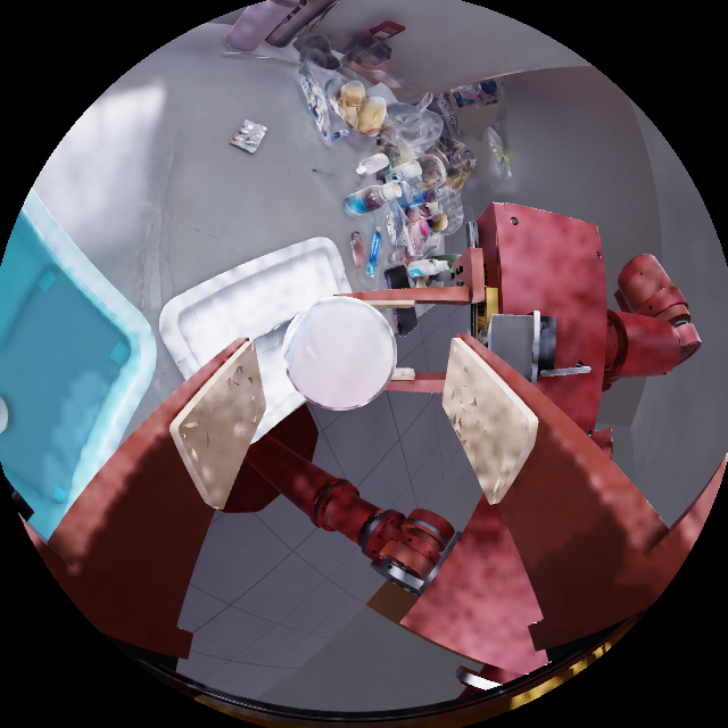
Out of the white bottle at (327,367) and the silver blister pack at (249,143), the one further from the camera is the silver blister pack.
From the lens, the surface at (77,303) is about 6.2 inches away.
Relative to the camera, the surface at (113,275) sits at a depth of 7.4 inches.
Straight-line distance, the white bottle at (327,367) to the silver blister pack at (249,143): 17.0 inches.
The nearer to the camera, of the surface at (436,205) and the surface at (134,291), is the surface at (134,291).
